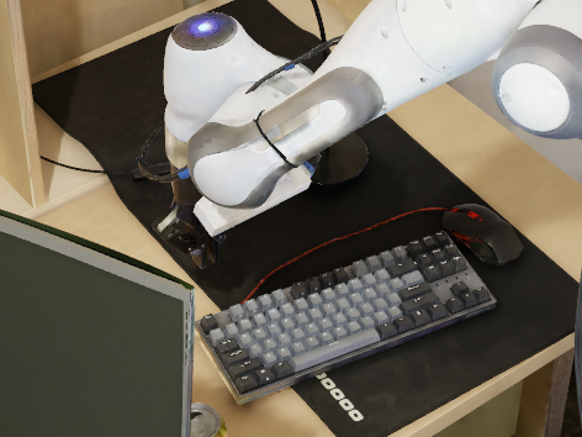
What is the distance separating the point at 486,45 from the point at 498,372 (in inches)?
25.01

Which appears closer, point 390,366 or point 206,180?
point 206,180

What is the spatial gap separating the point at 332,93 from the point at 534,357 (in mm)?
625

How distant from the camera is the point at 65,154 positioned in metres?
2.369

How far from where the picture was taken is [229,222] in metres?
1.868

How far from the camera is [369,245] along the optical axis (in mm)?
2266

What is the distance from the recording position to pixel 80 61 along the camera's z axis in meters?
2.519

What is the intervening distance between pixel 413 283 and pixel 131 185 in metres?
0.424

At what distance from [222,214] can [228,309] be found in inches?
11.84

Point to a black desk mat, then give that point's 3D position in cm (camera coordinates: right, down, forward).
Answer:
(372, 410), at (9.8, 22.8, 206.2)

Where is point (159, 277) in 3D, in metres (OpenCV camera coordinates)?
(-0.112, 0.050, 1.480)

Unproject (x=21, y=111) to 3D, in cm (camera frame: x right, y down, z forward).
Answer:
(-33.9, -13.4, 217.4)

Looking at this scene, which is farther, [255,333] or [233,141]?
[255,333]

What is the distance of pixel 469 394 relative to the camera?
82.11 inches

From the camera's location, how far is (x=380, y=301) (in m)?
2.151

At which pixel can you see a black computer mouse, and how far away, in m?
[493, 247], 2.224 m

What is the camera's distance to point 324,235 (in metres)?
2.279

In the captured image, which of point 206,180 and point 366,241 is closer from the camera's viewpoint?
point 206,180

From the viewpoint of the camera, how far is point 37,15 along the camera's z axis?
2.431m
